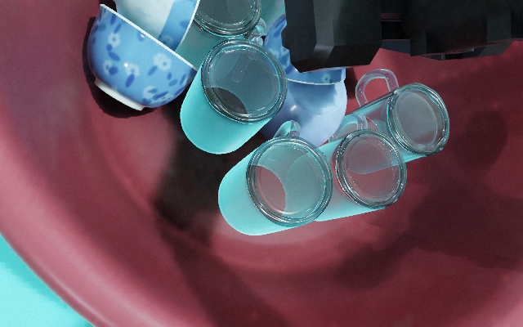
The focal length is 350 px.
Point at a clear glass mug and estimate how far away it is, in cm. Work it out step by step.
Position in the image: (285, 192)
Opposite edges: (247, 155), (306, 223)
Apparent size = √((306 - 247)² + (223 - 155)²) = 90 px
True size ≈ 5.9 cm
Depth = focal length · true size / apparent size = 350 · 5.9 / 90 = 22.9 cm
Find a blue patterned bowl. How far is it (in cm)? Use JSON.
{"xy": [146, 66], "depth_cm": 23.0}
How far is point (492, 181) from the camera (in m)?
0.285
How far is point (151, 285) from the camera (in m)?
0.147
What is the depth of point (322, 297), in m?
0.235
